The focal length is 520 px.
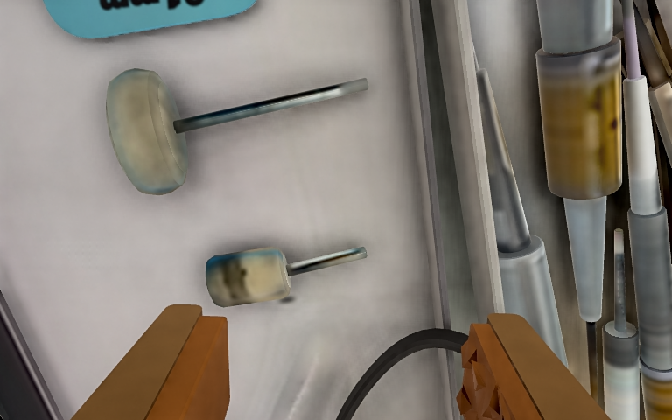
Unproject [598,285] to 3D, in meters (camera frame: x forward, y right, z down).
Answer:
(0.107, 0.054, 0.015)

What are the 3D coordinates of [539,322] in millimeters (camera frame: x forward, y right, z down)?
(107, 42, 23)

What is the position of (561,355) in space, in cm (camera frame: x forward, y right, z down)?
(11.1, 4.8, 3.1)

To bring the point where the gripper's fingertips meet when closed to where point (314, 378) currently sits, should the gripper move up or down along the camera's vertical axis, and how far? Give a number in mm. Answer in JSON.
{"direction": "down", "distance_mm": 22}

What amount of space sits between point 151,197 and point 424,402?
81mm

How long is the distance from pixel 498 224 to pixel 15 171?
97 mm

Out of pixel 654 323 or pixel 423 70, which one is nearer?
pixel 423 70

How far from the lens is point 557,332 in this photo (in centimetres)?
10.9

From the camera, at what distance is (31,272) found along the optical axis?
0.372ft

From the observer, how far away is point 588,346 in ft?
0.38

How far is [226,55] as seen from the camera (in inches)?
3.78

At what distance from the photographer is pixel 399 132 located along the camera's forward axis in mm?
102

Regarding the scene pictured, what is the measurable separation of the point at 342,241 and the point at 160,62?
1.98 inches

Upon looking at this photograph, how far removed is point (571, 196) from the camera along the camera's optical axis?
0.313 ft

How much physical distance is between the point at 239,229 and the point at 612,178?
0.07m

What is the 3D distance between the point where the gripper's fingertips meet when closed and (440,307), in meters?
0.04

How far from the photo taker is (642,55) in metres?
0.09

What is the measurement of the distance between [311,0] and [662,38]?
6.3 cm

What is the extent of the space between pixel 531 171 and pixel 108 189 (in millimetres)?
86

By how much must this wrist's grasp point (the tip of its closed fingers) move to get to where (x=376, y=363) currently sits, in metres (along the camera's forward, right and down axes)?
(0.047, 0.008, 0.014)

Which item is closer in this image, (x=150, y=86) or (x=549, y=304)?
(x=150, y=86)

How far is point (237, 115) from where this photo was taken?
9.1cm

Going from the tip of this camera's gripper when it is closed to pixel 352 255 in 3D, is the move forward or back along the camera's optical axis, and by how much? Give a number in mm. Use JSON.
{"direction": "forward", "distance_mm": 44}

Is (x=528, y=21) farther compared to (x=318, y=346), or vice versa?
(x=318, y=346)

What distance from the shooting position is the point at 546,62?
3.44 inches
